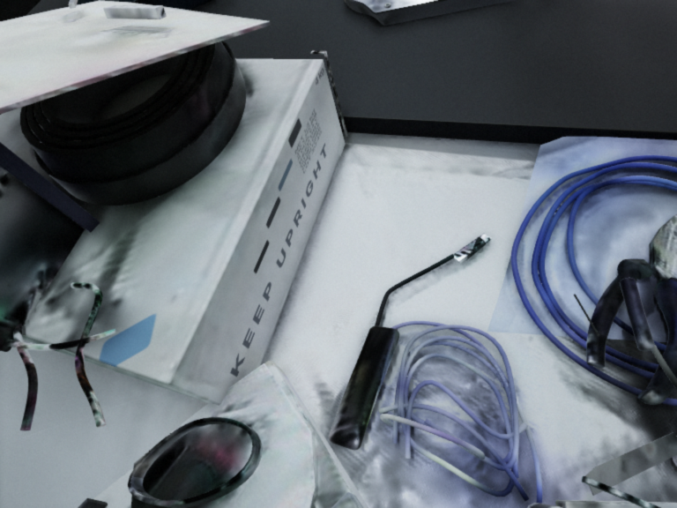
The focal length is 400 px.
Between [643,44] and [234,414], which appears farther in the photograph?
[643,44]

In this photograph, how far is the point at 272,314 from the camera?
1.216 feet

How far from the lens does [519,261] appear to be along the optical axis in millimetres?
367

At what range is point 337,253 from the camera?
0.411 metres

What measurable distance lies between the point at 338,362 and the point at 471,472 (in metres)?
0.132

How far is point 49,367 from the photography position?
0.411 meters

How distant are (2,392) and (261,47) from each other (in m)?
0.523

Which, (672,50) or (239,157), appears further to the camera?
(672,50)

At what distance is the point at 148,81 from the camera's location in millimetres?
431

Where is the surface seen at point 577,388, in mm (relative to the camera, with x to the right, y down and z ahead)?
(183, 103, 308)

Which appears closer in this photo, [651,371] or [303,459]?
[303,459]

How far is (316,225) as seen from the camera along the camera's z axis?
1.423 ft

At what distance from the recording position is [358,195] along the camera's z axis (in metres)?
0.443

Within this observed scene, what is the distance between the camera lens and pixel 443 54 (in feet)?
1.611

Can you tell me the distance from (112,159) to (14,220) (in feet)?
0.255

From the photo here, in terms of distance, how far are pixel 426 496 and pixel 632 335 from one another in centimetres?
20.4

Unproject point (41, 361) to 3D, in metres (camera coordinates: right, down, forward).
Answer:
(-0.308, 0.111, 0.417)
